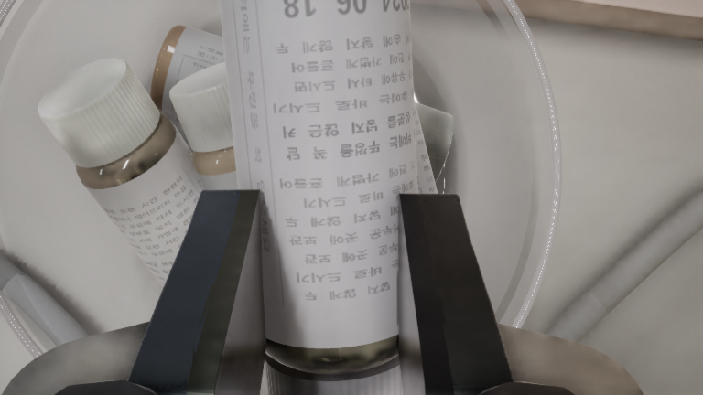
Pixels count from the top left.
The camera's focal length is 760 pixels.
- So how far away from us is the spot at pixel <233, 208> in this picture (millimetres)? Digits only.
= 88
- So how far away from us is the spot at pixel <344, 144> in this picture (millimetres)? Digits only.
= 88
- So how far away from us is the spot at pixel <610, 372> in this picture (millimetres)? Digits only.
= 67
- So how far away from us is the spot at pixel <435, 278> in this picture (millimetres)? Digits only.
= 75
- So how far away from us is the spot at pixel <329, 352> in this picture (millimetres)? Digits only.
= 94
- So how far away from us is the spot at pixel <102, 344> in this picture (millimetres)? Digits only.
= 71
